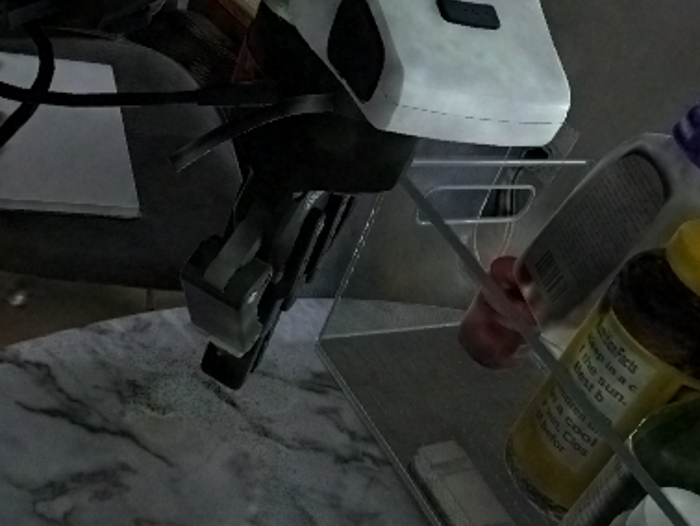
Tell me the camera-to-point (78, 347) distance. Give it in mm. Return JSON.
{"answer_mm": 532}

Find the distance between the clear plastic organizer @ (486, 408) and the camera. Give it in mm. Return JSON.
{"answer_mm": 483}

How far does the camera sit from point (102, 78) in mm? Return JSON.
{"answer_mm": 1284}

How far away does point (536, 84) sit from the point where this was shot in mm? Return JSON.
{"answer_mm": 325}

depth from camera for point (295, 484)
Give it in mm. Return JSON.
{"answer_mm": 513}

